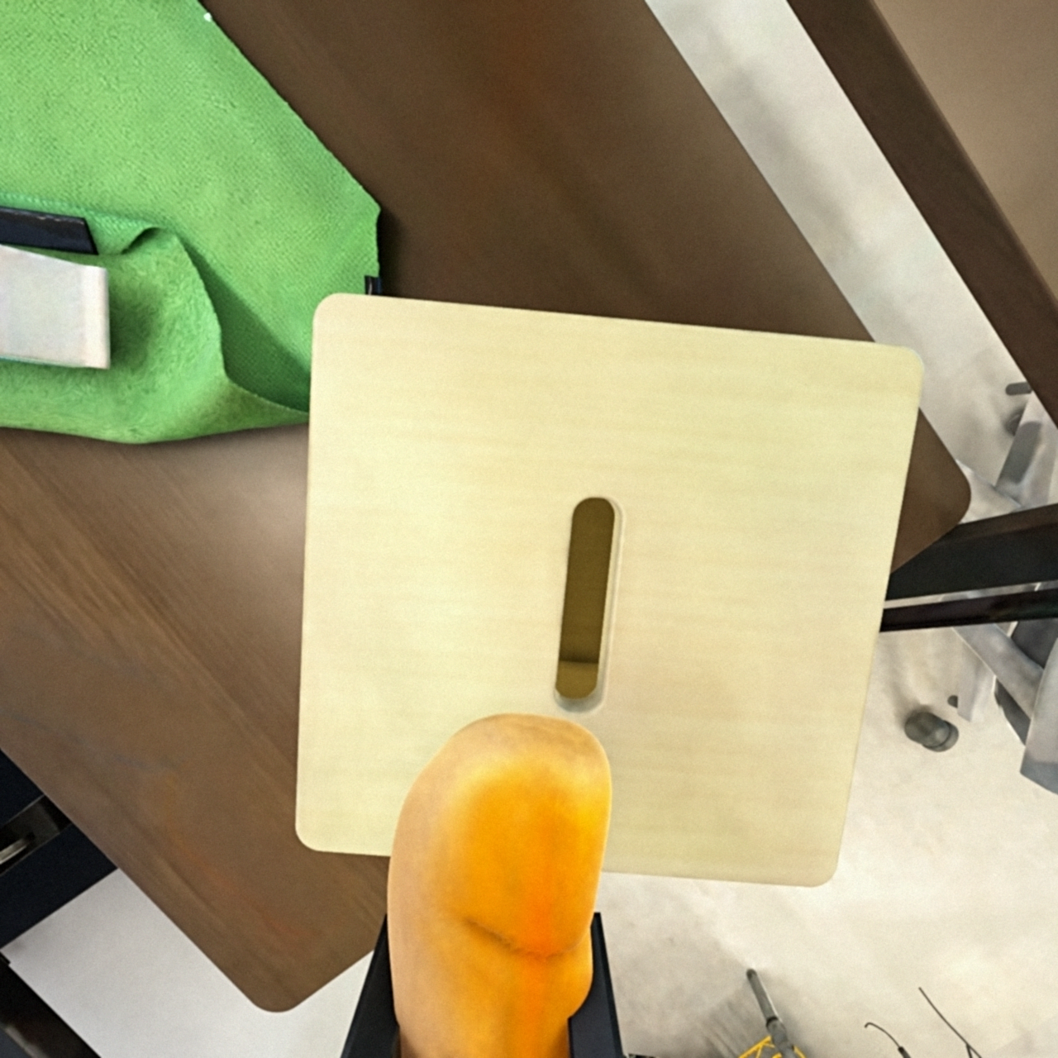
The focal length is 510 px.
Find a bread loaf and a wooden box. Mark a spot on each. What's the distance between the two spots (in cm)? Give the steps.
Bread loaf: pixel (518, 798), depth ≈ 6.9 cm
Wooden box: pixel (509, 568), depth ≈ 13.1 cm
Offset in the image plane ≈ 2.6 cm
Depth offset = 13.1 - 6.9 = 6.2 cm
Total distance = √(offset in the image plane² + depth offset²) = √(2.6² + 6.2²) = 6.7 cm
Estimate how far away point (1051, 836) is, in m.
1.03
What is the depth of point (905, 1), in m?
0.10
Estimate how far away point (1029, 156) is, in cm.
10.4
